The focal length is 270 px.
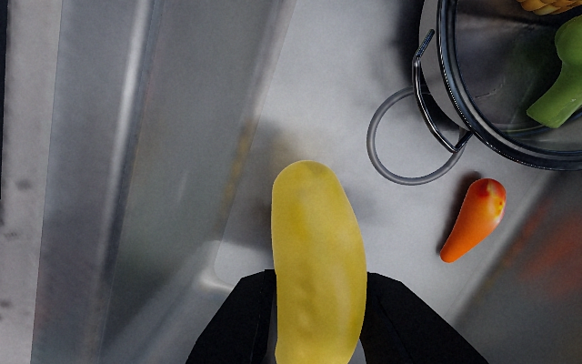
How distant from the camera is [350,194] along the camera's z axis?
127 mm

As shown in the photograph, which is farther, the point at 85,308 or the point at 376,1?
the point at 376,1

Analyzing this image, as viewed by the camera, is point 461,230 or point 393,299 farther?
point 461,230

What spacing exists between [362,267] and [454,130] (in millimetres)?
79

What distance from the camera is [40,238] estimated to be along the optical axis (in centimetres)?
6.2

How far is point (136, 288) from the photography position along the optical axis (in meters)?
0.079

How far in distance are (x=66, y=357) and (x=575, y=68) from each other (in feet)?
0.580

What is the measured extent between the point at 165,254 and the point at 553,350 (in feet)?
0.498

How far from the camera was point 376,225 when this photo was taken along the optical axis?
131 millimetres

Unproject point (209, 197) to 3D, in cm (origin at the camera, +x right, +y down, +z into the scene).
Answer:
(-3.5, 0.7, 11.4)

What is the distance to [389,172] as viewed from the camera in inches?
4.81

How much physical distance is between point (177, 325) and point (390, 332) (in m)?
0.096

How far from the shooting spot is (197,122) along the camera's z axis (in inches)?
3.03

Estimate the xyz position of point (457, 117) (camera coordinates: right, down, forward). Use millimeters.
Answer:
(64, -25, 103)

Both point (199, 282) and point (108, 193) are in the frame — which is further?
point (199, 282)

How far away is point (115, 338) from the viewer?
0.078 meters

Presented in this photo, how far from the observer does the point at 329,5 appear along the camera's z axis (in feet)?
0.341
